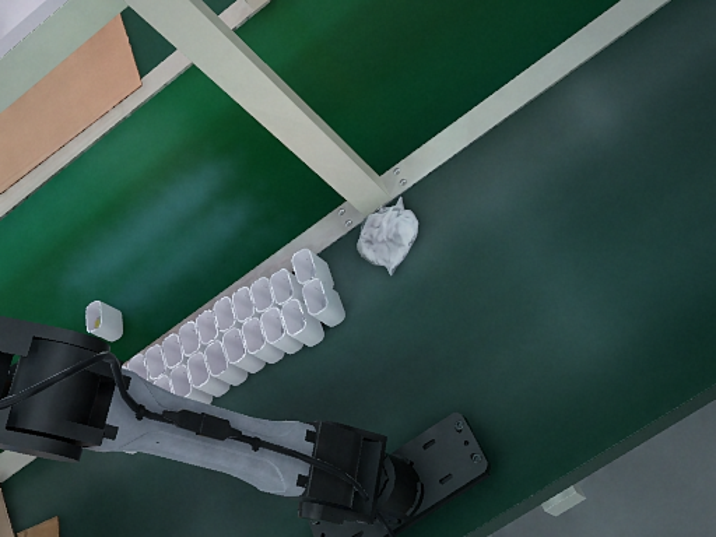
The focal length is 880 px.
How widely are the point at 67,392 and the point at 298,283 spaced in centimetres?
43.9

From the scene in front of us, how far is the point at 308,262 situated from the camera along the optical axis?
1.068 m

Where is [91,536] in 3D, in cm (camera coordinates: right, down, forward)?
(-33.1, 33.2, 109.2)

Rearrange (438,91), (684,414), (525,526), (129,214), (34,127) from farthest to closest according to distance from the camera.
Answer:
(525,526) > (34,127) > (129,214) > (438,91) > (684,414)

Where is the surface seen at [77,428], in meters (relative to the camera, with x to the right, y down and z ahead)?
(-0.206, 0.118, 0.646)

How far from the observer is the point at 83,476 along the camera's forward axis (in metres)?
1.137

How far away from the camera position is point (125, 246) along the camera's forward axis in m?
1.273

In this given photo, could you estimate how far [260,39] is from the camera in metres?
1.301

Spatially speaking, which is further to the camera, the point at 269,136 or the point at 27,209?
the point at 27,209

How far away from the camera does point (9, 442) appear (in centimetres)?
62.4

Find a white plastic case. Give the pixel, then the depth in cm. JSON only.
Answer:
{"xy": [108, 323], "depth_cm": 118.5}

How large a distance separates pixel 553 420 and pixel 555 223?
0.703ft

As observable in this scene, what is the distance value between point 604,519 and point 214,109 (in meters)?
0.962

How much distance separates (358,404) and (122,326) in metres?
0.406

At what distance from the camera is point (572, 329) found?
0.889m

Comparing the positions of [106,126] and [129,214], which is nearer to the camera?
[129,214]

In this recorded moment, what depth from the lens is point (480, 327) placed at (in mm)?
940

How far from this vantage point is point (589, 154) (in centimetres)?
95.6
